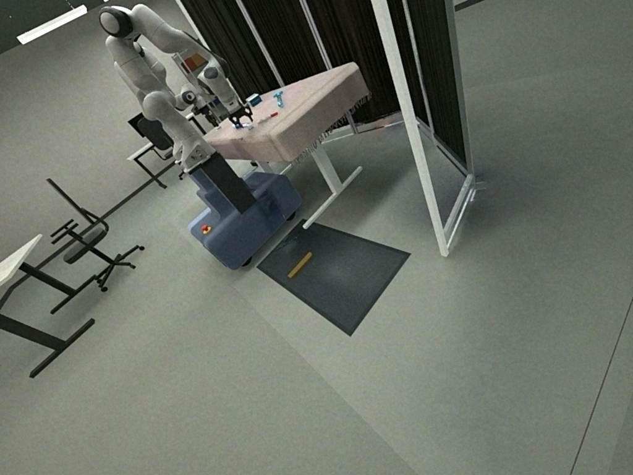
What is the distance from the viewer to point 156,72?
1739mm

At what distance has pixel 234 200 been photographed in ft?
5.469

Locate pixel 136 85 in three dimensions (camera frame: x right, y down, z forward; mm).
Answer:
(-883, -747, 1273)

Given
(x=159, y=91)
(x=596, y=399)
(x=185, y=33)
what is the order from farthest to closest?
(x=159, y=91) → (x=185, y=33) → (x=596, y=399)

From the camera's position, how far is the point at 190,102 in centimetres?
191.8

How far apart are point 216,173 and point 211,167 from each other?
39 mm

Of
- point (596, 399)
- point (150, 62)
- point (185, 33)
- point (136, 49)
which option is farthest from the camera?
point (150, 62)

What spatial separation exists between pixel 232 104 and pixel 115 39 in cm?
54.4

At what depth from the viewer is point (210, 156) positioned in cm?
149.3

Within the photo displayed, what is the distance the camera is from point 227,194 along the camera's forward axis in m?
1.629

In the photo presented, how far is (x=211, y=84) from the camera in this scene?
1.224 metres

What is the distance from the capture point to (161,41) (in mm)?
1159

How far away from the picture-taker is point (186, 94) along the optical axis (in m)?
1.886

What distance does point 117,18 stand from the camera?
1.070 metres

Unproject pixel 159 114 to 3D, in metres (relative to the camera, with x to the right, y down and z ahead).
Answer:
(-0.781, -0.612, 1.289)

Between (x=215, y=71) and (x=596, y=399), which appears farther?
(x=215, y=71)

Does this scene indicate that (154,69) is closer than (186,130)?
No

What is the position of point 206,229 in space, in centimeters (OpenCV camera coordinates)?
(-76.0, -5.7, 178.7)

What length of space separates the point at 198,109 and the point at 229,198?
91.8 centimetres

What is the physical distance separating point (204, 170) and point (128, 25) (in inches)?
26.37

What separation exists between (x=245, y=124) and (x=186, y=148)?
0.407 m

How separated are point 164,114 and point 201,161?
0.278 meters

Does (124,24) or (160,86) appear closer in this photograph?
(124,24)
